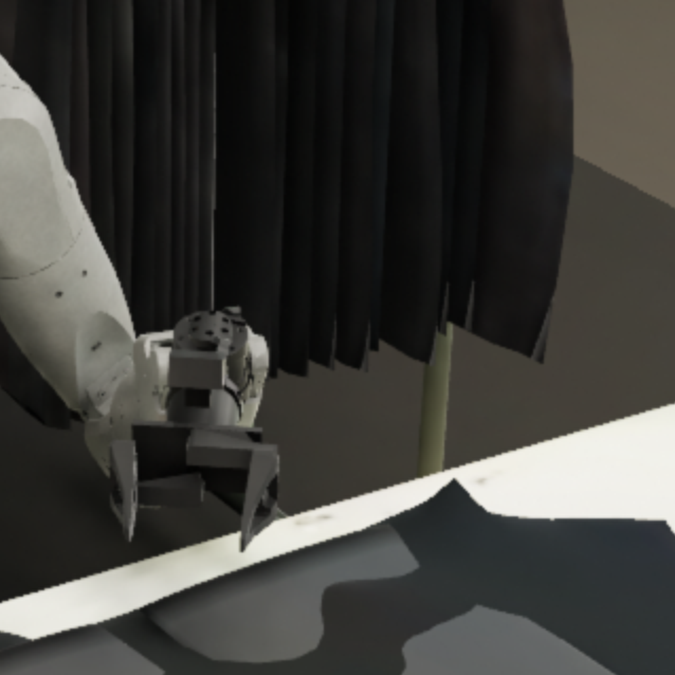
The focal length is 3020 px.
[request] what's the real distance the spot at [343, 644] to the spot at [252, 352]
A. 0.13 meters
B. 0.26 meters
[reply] B
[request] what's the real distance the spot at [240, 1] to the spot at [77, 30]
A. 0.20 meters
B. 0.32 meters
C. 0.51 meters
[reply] A
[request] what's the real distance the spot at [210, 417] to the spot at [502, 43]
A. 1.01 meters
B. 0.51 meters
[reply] A
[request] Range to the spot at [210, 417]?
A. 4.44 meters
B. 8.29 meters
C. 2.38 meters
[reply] C
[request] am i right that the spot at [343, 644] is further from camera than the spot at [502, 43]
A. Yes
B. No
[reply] B
